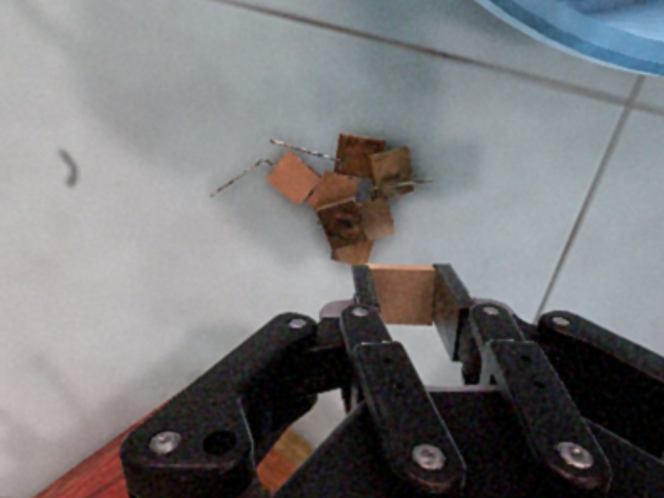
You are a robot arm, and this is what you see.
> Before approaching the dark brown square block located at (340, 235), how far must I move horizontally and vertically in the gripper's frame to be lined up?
left: 0.021 m, down: 0.010 m
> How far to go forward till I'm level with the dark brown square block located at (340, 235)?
0.095 m
